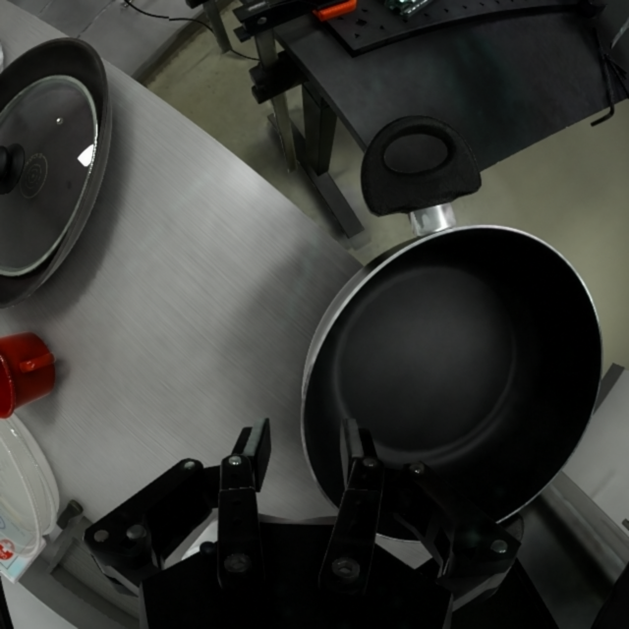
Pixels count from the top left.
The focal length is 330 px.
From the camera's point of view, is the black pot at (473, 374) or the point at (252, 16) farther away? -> the black pot at (473, 374)
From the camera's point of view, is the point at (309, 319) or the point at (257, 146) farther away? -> the point at (257, 146)
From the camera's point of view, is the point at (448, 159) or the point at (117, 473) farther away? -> the point at (117, 473)
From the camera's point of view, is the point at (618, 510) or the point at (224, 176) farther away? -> the point at (618, 510)
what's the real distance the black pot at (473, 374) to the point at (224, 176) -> 30.2 cm
